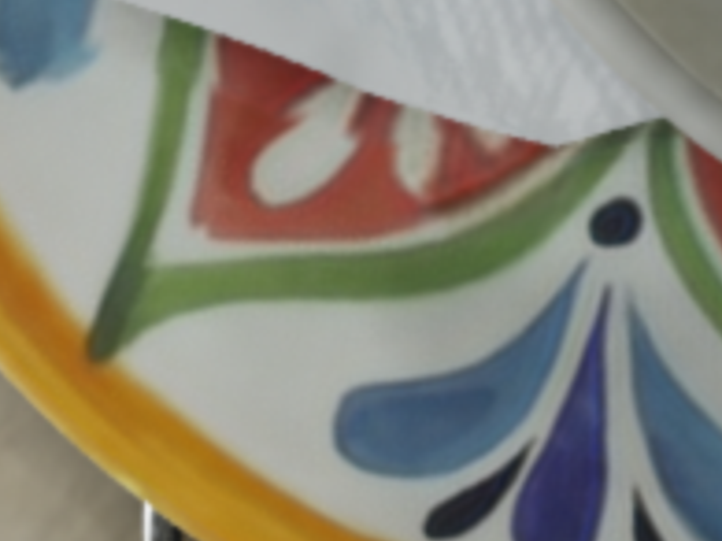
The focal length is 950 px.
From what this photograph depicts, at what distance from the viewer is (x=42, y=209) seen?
0.356 ft

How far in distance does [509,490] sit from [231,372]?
1.53 inches

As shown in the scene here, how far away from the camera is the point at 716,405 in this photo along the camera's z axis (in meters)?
0.133

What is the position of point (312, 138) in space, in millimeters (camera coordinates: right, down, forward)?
(-7, -17, 122)

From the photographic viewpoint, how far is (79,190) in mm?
110

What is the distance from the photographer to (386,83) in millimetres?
117

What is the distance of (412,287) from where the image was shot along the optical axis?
0.406 ft

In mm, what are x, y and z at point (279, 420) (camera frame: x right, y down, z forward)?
(-11, 19, 117)

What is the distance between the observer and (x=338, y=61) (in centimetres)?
11.4

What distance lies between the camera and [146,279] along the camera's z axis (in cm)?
11.2

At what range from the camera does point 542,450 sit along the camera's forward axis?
0.414 ft

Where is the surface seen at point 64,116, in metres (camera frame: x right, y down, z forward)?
(-0.036, -0.018, 0.109)

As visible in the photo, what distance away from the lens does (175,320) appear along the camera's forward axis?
0.372ft
